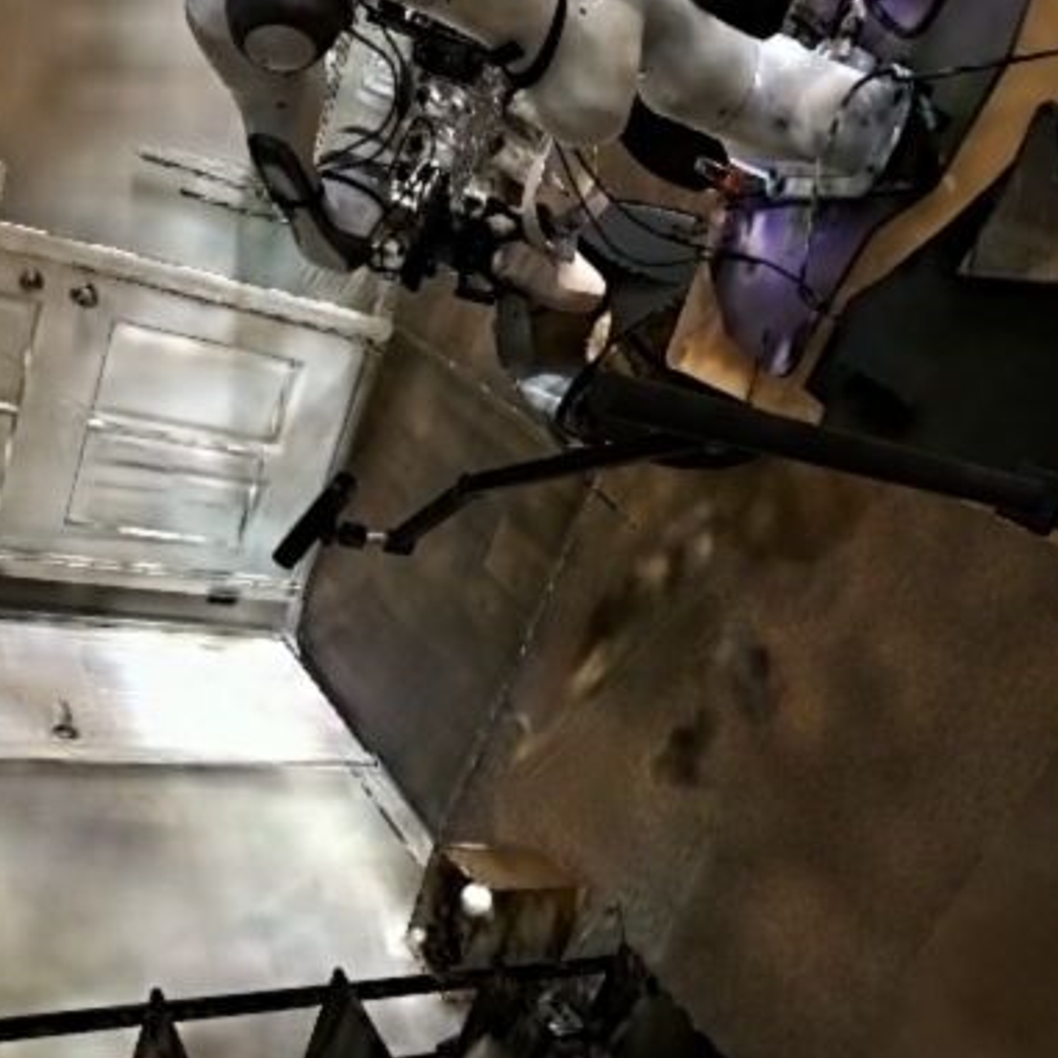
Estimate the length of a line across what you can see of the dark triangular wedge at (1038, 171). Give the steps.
Actual span ≈ 18.2 cm
Endpoints: (1029, 282), (1045, 102)
Span in the image = √((1045 - 1029)² + (282 - 102)²) = 181 px
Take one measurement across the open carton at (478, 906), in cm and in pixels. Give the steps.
Actual span ≈ 41.1 cm
Endpoints: (413, 910), (583, 902)
Span in the image = √((583 - 413)² + (910 - 902)²) = 170 px
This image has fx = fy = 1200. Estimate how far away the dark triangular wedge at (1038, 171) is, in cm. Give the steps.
Depth = focal length × actual span / span in the image = 1200 × 18.2 / 181 = 120.7 cm
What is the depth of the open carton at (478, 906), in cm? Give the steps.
Depth = focal length × actual span / span in the image = 1200 × 41.1 / 170 = 290.1 cm
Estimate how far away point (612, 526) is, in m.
2.889
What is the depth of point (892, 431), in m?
1.348
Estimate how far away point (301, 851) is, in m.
3.192
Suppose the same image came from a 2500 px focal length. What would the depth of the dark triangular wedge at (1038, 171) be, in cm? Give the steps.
Depth = focal length × actual span / span in the image = 2500 × 18.2 / 181 = 251.4 cm
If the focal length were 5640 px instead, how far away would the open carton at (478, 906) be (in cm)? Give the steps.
Depth = focal length × actual span / span in the image = 5640 × 41.1 / 170 = 1363.6 cm
